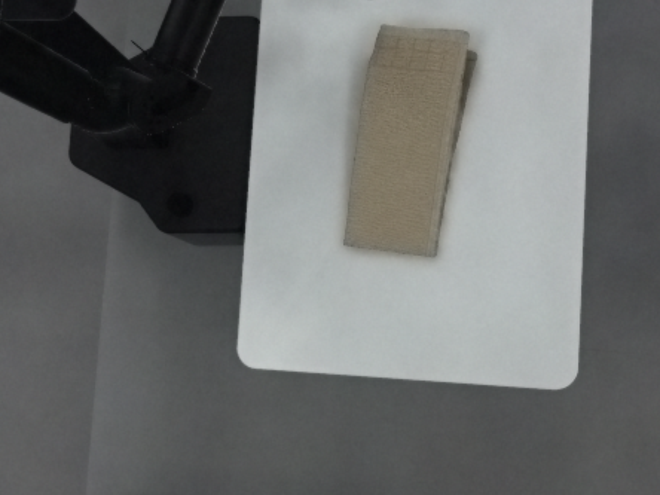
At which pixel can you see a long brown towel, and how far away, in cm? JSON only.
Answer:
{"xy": [400, 69], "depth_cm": 114.2}

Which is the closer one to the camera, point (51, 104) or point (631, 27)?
point (51, 104)

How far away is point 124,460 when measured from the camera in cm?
198.0

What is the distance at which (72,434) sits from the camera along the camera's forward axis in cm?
202.7

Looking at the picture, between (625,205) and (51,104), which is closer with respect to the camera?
(51,104)

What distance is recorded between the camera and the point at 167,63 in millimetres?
995

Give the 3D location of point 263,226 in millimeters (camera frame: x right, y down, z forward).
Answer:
(-127, -34, 1200)

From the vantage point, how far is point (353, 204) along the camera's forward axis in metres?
1.15

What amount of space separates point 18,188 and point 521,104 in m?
1.78

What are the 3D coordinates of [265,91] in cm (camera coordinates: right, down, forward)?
(-12.7, -29.4, 124.6)

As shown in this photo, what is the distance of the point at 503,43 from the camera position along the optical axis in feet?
3.85

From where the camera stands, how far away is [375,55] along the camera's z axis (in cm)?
115.0

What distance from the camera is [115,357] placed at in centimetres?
204.5

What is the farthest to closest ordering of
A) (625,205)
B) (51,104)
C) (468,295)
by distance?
(625,205)
(468,295)
(51,104)

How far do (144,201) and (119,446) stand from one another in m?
0.83

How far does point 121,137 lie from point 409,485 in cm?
127.7

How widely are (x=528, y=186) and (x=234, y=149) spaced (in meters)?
0.89

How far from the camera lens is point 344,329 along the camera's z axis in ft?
3.73
